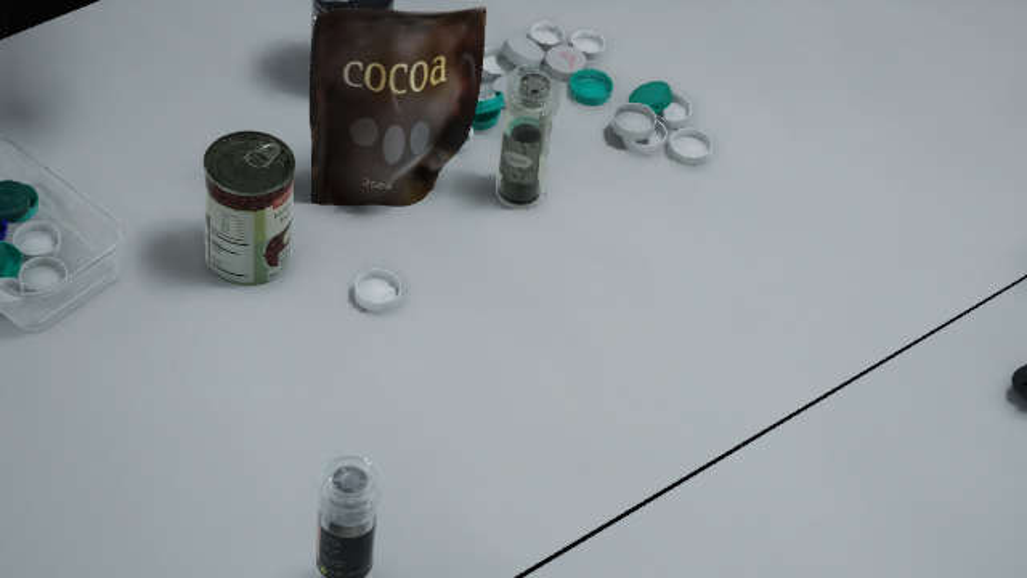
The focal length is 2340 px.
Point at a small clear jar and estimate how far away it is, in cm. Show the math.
Location: (520, 180)
Endpoints: (502, 133), (550, 139)
Apparent size = √((550 − 502)² + (139 − 133)²) = 48 px
True size ≈ 4.1 cm
Distance = focal length × true size ÷ apparent size = 2340 × 4.1 ÷ 48 = 199.9 cm
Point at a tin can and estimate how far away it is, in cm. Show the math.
Location: (231, 252)
Endpoints: (249, 130), (249, 285)
Apparent size = 285 − 130 = 155 px
True size ≈ 13.0 cm
Distance = focal length × true size ÷ apparent size = 2340 × 13.0 ÷ 155 = 196.3 cm
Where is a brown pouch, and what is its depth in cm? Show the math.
Location: (398, 81)
Endpoints: (310, 106), (476, 106)
Apparent size = 476 − 310 = 166 px
True size ≈ 14.4 cm
Distance = focal length × true size ÷ apparent size = 2340 × 14.4 ÷ 166 = 203.0 cm
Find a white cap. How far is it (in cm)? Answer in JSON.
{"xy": [644, 124], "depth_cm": 213.6}
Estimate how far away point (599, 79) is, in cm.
219.0
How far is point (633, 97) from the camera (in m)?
2.16
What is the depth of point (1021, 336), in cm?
201.3
